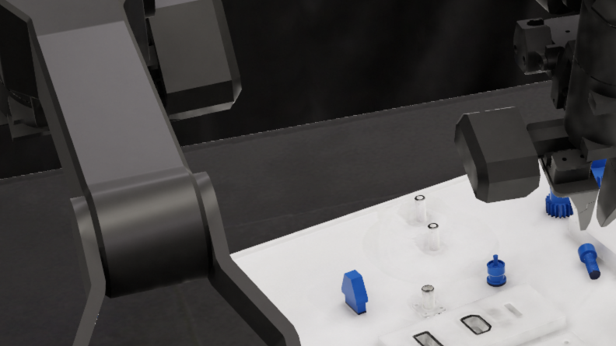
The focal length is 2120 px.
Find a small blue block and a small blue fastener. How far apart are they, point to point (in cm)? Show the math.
Small blue block: at (357, 302), depth ≈ 142.7 cm
Small blue fastener: at (589, 256), depth ≈ 146.3 cm
Difference in the image plane ≈ 16.3 cm
Depth difference = 146.3 - 142.7 = 3.6 cm
Total distance = sqrt(difference in the image plane^2 + depth difference^2) = sqrt(16.3^2 + 3.6^2) = 16.7 cm
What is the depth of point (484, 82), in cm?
261.9
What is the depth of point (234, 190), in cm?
160.1
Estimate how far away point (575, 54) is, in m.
1.296
